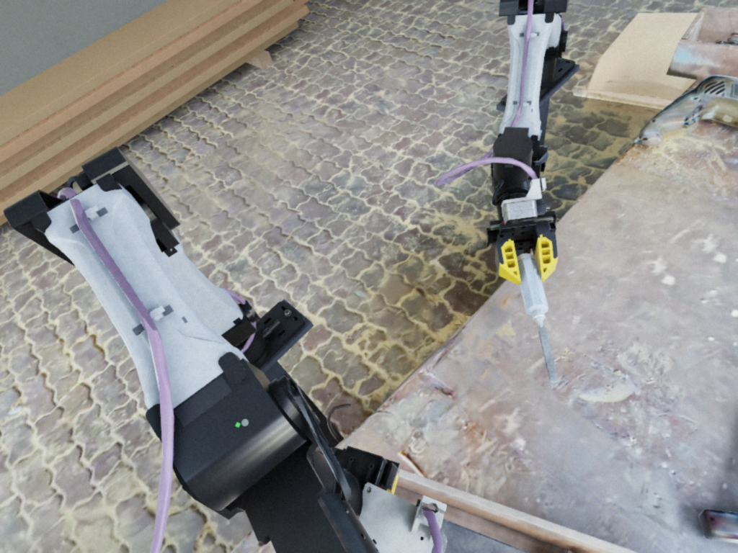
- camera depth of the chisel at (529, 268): 65.1 cm
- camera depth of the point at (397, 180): 205.2 cm
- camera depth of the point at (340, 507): 29.9 cm
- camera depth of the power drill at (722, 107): 81.0 cm
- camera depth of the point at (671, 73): 94.8 cm
